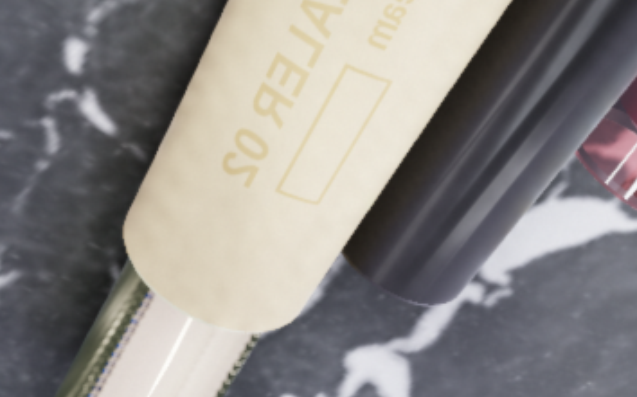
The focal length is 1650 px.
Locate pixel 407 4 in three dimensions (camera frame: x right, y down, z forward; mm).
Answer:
(7, -16, 132)

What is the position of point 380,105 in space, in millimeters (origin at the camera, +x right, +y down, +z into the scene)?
(5, -8, 138)

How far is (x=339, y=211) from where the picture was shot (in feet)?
0.475

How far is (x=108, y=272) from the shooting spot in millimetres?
170

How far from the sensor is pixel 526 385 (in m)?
0.194

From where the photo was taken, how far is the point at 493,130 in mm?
145

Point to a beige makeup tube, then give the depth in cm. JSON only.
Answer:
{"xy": [242, 218], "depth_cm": 14.4}

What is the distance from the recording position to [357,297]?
17.9 centimetres

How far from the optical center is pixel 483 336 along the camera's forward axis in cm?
18.7

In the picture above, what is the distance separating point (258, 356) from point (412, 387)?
2.0cm

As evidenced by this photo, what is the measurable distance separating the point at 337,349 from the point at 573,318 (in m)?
0.027

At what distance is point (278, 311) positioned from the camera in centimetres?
15.1

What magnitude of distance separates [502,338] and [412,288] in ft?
0.114

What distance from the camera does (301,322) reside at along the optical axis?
0.180m
